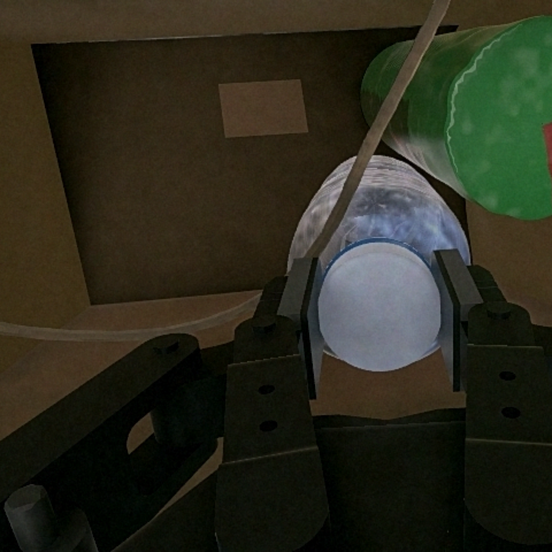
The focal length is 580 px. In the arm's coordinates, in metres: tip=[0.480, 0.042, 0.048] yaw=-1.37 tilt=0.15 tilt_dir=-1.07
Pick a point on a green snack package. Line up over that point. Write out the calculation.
Green snack package: pixel (518, 89)
Spot straight below the gripper: (375, 289)
Offset right in the picture ≈ 0.057 m
Offset up in the picture ≈ 0.048 m
Picture right, in the arm's axes = (cos(yaw), sin(yaw)) = (cos(-1.37), sin(-1.37)) = (0.199, -0.980)
Picture up, in the arm's axes = (-sin(yaw), cos(yaw)) = (0.980, 0.199)
Move = offset right × picture right + offset up × picture up = 0.057 × (0.199, -0.980) + 0.048 × (0.980, 0.199) = (0.058, -0.046) m
Goal = tip + move = (0.480, 0.042) + (0.058, -0.046) = (0.538, -0.004) m
Length of the move = √(0.058² + (-0.046)²) = 0.074 m
Lined up already (within 0.02 m)? 0.074 ≥ 0.02, so no
